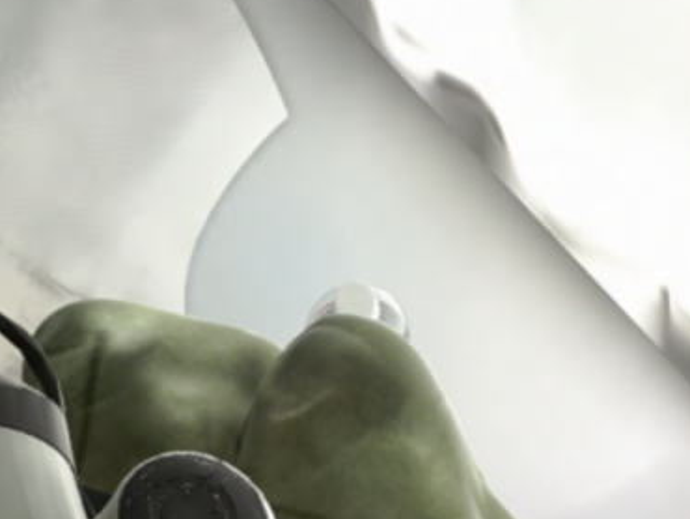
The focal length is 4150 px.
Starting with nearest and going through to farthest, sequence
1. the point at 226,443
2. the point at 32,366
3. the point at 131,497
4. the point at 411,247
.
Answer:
the point at 131,497, the point at 32,366, the point at 226,443, the point at 411,247

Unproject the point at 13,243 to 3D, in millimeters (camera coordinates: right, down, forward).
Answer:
(-211, -10, 2651)

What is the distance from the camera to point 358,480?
2225mm

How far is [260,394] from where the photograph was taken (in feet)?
7.381

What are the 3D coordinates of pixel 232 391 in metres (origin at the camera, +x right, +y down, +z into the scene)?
(-0.063, 0.074, 2.320)

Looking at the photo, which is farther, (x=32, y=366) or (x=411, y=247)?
(x=411, y=247)

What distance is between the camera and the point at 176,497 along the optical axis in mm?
1915

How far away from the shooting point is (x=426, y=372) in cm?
226.3

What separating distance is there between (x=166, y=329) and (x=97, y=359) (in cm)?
4.4

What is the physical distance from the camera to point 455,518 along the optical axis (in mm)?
2236

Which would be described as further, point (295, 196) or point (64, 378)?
point (295, 196)

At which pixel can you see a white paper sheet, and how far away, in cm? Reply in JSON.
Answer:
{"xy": [2, 27], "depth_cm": 271.6}

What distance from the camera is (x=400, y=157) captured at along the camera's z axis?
2689 mm

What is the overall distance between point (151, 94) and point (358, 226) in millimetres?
163

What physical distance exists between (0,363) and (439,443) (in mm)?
463

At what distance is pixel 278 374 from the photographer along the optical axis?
2242 millimetres

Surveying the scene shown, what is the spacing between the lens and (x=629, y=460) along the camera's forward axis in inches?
102.02

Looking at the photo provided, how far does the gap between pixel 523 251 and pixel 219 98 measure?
0.734ft
